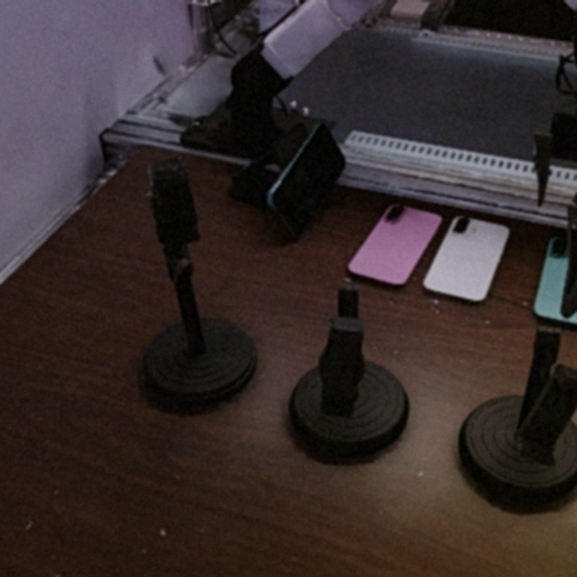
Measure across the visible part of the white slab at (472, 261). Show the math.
Physical span ≈ 7.2 cm
Endpoints: (438, 249), (495, 270)
Apparent span = sqrt((495 - 438)^2 + (270 - 249)^2) = 61 px
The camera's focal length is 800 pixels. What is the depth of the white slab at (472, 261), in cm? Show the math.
Distance = focal length * physical span / apparent span = 800 * 7.2 / 61 = 94.4 cm
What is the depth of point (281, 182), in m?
0.942
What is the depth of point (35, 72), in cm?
99.0
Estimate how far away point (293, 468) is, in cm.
71.5
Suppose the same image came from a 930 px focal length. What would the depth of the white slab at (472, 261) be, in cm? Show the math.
Distance = focal length * physical span / apparent span = 930 * 7.2 / 61 = 109.8 cm
